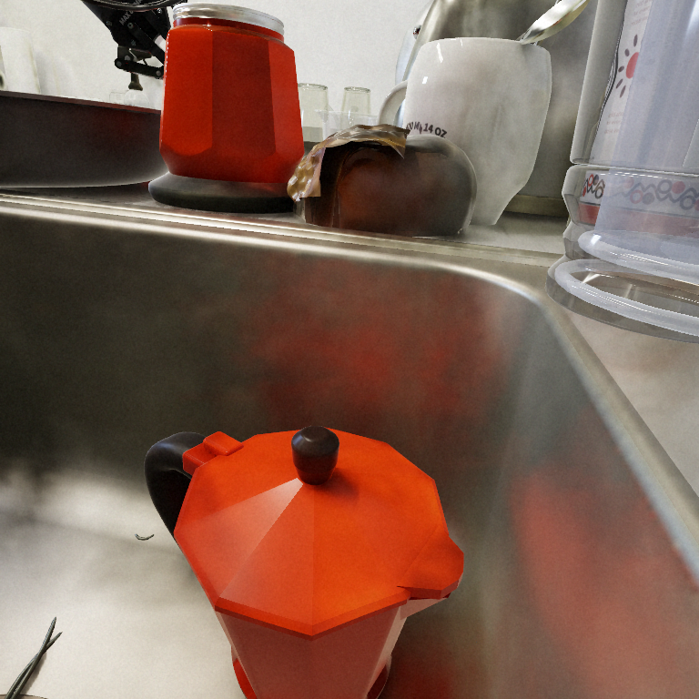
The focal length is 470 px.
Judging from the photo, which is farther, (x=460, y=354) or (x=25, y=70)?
(x=25, y=70)

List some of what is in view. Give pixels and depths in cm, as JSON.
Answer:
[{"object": "utensils", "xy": [567, 7], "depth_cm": 27.5}, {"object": "dark bag", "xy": [396, 165], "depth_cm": 26.1}, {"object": "red container", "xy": [245, 83], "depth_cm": 28.6}, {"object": "red moka pot", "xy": [319, 581], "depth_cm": 15.3}]

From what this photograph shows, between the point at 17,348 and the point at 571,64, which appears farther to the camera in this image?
the point at 571,64

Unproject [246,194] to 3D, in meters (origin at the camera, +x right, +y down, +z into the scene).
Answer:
(-0.066, -0.100, 0.300)

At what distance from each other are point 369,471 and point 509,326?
0.283ft

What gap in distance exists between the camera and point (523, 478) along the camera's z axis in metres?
0.164

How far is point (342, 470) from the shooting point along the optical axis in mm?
190

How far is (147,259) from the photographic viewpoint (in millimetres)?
250

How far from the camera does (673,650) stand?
6.6 centimetres

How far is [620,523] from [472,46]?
0.299 m

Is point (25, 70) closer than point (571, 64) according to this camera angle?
No

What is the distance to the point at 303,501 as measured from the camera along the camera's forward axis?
17.3 cm

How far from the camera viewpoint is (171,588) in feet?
0.816

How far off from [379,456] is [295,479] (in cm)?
4.6

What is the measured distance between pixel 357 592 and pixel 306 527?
0.091 ft

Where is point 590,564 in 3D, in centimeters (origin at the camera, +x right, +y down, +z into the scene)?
(5.1, 4.5, 9.8)

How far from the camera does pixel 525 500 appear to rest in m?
0.158

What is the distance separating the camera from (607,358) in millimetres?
126
